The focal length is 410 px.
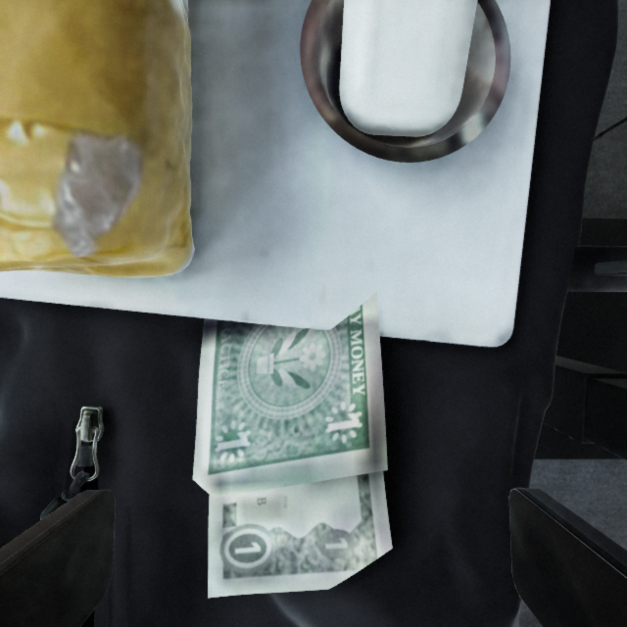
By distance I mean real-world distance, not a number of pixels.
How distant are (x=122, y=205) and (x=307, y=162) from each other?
0.08 meters

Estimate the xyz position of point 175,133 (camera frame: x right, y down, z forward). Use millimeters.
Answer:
(-37, -48, 110)

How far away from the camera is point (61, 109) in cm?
8.9

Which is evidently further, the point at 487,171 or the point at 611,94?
the point at 611,94

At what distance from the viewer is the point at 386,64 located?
0.12 m

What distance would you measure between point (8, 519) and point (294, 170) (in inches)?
6.68

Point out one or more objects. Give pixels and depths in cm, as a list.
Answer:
- dollar bills (309, 468): 14.6 cm

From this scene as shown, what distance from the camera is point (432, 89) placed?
0.13 metres

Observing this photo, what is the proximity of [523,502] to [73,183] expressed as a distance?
4.52 inches

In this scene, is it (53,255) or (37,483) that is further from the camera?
(37,483)

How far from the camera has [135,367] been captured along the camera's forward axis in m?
0.16

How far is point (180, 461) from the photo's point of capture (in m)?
0.17

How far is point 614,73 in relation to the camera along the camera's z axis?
2.893 ft

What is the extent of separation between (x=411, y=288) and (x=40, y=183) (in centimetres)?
11.6

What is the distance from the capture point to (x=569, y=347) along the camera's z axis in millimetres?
709

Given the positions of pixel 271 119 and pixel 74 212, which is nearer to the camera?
pixel 74 212

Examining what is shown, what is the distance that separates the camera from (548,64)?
0.519 ft

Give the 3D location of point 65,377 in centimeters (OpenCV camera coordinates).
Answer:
(-9.5, 2.5, 15.7)
